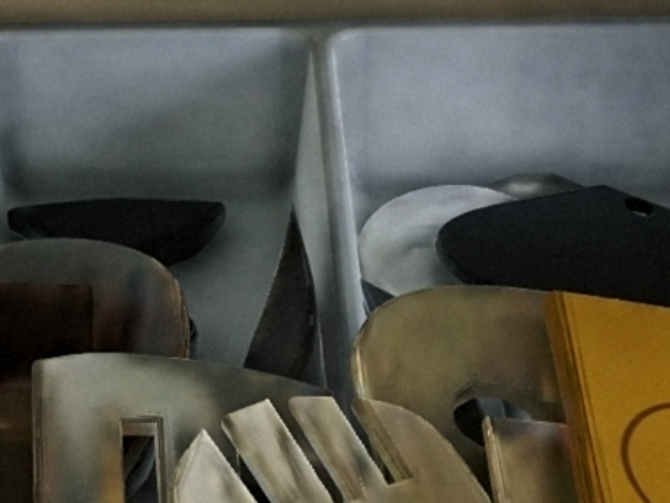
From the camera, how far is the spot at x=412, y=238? 23.1 inches.
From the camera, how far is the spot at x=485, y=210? 23.0 inches.
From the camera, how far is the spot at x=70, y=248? 19.3 inches.
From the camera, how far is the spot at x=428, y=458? 15.8 inches.
